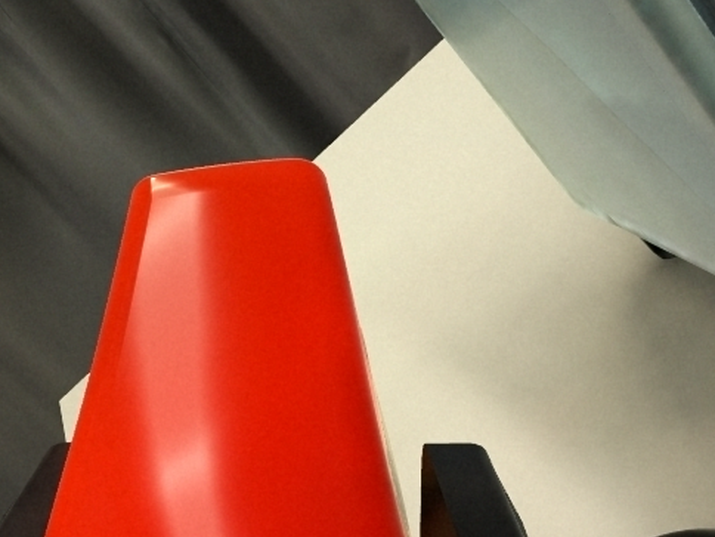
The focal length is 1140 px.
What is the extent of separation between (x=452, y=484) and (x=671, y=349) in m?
0.301

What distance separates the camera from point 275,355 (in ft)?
0.347

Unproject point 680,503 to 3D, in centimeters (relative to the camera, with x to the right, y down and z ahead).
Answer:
(9.4, 6.9, 33.6)

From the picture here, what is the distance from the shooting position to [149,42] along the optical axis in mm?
1730

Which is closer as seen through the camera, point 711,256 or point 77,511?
point 77,511

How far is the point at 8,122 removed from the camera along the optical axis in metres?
1.791

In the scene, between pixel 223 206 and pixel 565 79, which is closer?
pixel 223 206

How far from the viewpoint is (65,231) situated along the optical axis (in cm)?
191.1

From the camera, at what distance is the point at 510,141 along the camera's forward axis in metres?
0.656

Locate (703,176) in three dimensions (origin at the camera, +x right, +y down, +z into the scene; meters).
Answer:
(0.089, -0.024, 0.297)

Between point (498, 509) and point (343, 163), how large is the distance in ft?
2.488

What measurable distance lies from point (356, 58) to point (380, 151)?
93.0cm

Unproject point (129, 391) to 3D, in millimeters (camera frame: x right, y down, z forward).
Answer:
(-21, 11, 105)

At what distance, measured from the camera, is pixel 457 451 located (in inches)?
4.82

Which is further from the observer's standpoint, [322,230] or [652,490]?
[652,490]

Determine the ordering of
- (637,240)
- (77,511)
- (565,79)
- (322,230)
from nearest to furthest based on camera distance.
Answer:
(77,511) < (322,230) < (565,79) < (637,240)

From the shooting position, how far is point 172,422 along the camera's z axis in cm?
10.2

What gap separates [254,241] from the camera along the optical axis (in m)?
0.116

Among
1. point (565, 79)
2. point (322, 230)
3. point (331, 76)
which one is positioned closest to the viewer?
point (322, 230)

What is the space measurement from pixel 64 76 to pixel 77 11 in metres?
0.104

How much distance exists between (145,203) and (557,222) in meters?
0.428

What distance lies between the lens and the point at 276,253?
0.115m
